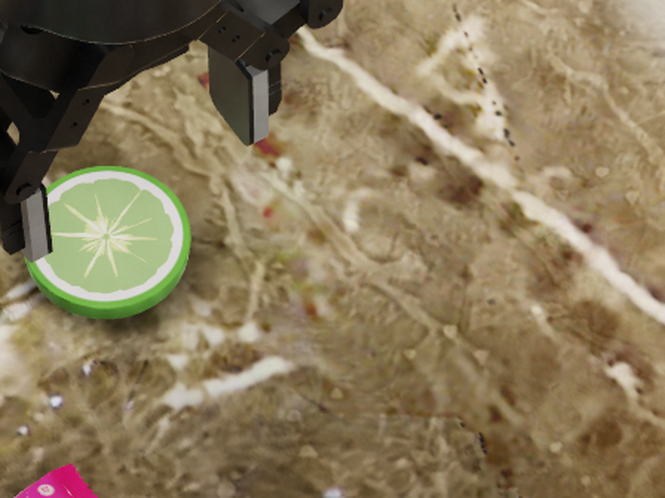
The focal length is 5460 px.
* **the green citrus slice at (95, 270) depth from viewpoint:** 1.6 m.
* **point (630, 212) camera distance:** 1.6 m.
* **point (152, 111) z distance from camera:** 1.7 m.
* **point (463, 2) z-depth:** 1.7 m.
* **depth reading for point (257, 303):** 1.6 m.
